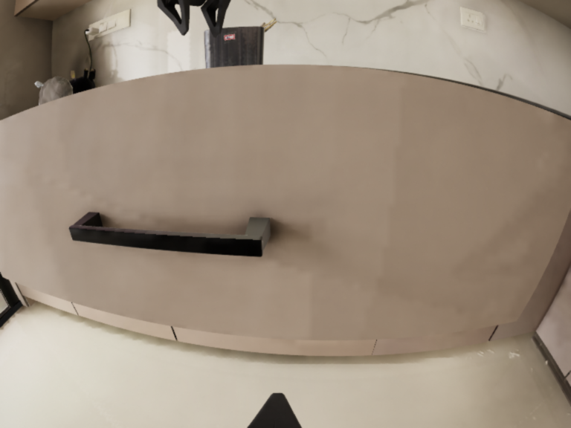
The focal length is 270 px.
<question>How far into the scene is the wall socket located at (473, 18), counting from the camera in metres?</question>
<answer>about 0.727m</answer>
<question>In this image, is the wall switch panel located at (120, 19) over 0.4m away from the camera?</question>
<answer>yes</answer>
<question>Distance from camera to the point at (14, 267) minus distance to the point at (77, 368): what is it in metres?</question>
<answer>about -0.459m</answer>
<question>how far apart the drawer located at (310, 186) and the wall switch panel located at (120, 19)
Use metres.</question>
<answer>about 1.322m</answer>
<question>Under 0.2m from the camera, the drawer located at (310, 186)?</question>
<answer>yes</answer>
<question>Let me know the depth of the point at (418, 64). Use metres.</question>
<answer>about 0.856m</answer>
